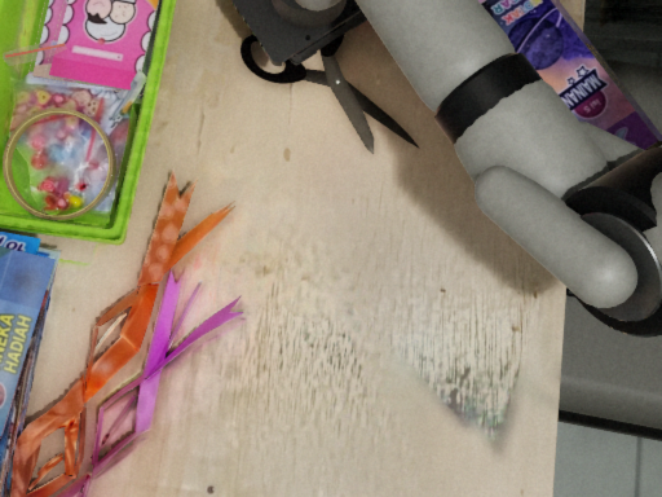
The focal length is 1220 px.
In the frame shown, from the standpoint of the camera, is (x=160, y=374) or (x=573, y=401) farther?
(x=573, y=401)

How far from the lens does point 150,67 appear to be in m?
0.941

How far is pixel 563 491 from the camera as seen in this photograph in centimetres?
168.5

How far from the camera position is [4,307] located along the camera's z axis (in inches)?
34.95

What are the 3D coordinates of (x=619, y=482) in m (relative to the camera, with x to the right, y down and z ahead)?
(0.397, 0.321, 1.682)

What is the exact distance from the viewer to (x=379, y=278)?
952 millimetres

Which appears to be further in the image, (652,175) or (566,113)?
(566,113)

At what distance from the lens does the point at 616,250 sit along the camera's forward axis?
0.628m

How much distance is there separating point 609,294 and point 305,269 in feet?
1.210

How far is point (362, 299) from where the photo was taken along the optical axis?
0.949 metres

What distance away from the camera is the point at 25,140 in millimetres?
970

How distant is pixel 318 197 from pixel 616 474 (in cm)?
89.3

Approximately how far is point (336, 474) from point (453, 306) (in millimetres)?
156

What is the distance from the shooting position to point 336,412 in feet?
3.055

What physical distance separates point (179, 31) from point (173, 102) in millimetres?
62

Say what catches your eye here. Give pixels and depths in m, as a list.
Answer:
- purple ribbon strips (166, 321): 0.941 m
- black handled scissors (360, 101): 0.982 m
- orange ribbon strips (23, 461): 0.905 m
- tape roll (10, 180): 0.962 m

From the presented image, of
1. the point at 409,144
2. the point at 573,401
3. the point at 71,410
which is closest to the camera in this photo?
the point at 71,410

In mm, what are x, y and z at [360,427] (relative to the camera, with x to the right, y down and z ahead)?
(22, 136, 928)
